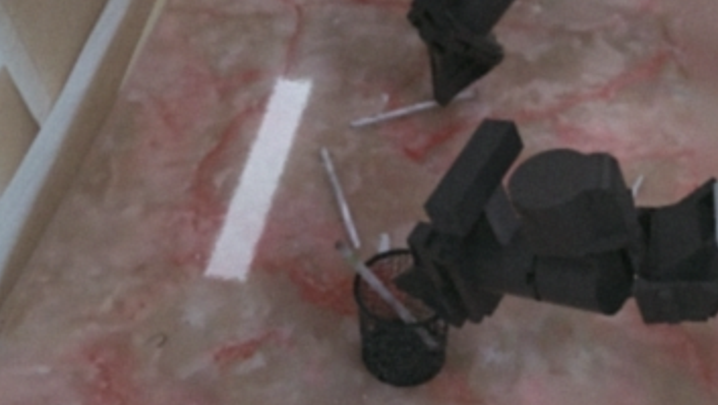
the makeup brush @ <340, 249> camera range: 0.92 m
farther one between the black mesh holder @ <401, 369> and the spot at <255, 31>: The spot at <255, 31>
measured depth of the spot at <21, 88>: 0.97 m
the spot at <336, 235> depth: 1.11 m
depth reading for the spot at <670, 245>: 0.74 m
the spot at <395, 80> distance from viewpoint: 1.28 m
